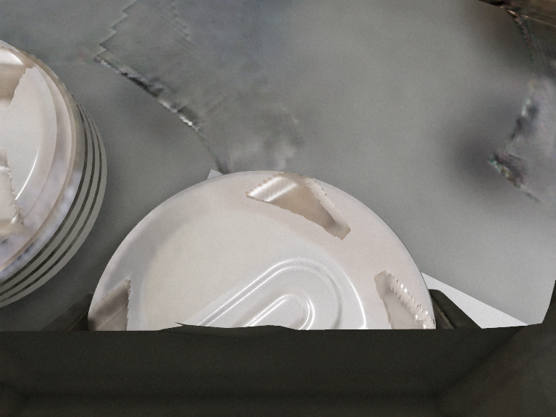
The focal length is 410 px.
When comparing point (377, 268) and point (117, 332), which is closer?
point (117, 332)

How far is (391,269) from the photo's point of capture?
0.291ft

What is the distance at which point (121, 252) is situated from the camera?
91 millimetres

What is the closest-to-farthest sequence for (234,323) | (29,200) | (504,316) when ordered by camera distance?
(234,323) < (29,200) < (504,316)

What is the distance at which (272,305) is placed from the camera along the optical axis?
82mm

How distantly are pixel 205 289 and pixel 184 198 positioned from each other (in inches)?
0.90

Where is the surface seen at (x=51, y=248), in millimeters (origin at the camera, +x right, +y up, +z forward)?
(-63, -11, 114)

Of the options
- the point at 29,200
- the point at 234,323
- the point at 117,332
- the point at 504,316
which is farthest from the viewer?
the point at 504,316

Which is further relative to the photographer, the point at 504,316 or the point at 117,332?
the point at 504,316

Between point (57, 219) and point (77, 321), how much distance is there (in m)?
0.032

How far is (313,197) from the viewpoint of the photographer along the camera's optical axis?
0.098m

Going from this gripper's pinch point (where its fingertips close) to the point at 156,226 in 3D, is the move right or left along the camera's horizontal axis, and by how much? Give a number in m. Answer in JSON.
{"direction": "left", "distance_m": 0.023}

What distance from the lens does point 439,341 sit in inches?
0.72

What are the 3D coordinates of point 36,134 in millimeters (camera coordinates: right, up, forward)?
(-62, 19, 105)

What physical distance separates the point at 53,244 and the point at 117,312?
0.039 meters

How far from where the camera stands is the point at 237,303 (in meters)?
0.083

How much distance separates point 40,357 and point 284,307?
0.067m

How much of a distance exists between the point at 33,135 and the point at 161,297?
0.188 ft

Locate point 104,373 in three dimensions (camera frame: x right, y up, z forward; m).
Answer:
(-0.008, -0.007, 0.019)

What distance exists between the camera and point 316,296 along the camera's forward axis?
0.083 m

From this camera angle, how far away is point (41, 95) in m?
0.109

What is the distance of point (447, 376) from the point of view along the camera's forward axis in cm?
1.8

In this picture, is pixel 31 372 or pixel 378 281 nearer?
pixel 31 372

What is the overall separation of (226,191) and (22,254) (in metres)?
0.057

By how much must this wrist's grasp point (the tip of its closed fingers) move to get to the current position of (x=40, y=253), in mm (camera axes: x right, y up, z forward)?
(-61, 14, 1)

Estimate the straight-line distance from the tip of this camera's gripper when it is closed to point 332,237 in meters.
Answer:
0.034
